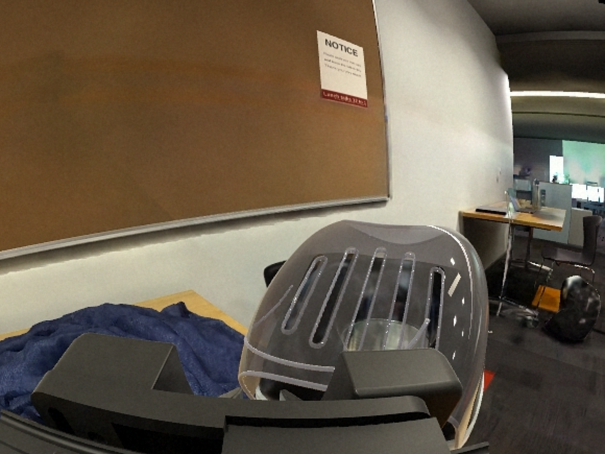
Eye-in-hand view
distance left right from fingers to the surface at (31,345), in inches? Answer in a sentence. Measured left/right from the fingertips, the surface at (31,345) sits 12.9 in to the left.
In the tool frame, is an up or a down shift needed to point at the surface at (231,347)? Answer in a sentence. To aim directly at the surface at (231,347), the end effector must shift, in its own frame, down.
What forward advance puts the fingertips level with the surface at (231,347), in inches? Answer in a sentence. The approach depth from the fingertips to the surface at (231,347) is about 11.8 in.
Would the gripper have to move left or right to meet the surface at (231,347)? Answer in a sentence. To bring the tool in line with the surface at (231,347), nudge it left.
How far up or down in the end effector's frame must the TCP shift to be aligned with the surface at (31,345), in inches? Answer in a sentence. The gripper's vertical error to the surface at (31,345), expressed in its own frame, is 5.0 in down.
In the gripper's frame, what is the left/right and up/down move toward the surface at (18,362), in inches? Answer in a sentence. To line the gripper up with the surface at (18,362) in its own frame, it should move 13.6 in to the left and 5.5 in down.
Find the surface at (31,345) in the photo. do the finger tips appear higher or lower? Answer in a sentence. In the photo, the finger tips appear lower than the surface at (31,345).
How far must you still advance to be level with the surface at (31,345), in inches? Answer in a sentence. The along-axis distance from the fingertips to the surface at (31,345) works out to 5.5 in.
